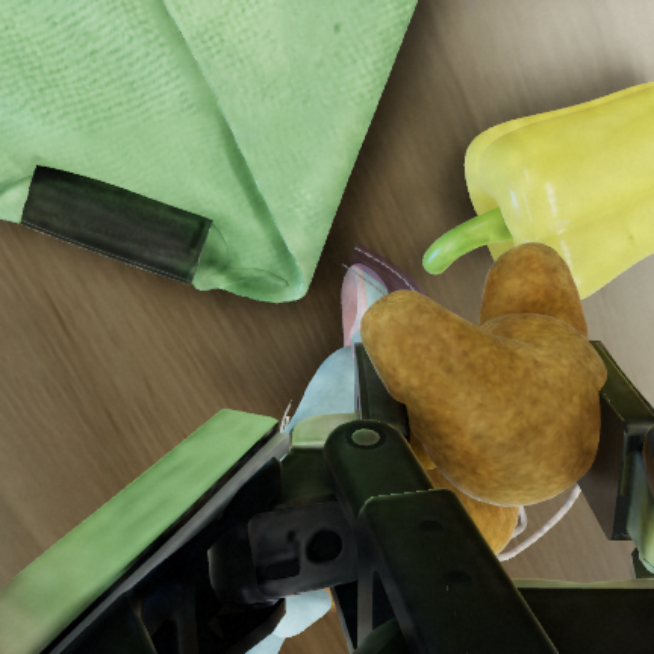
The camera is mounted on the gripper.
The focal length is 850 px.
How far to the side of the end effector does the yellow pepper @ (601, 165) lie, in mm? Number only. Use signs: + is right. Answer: 32
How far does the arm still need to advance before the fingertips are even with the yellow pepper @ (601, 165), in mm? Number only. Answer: 36
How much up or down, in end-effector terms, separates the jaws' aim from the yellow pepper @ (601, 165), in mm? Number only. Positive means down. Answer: -38
